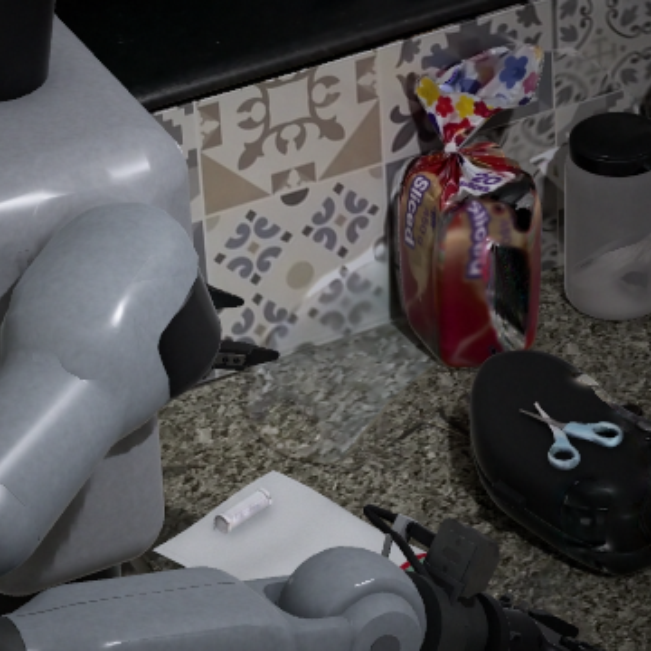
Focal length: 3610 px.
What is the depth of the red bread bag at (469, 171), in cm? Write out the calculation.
True span ≈ 28.2 cm
Endpoints: (468, 366), (471, 56)
Apparent span = √((471 - 468)² + (366 - 56)²) = 310 px
Depth = focal length · true span / apparent span = 3610 · 28.2 / 310 = 328.4 cm
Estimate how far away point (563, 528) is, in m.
3.020
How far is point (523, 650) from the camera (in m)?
2.469
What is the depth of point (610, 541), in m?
2.993
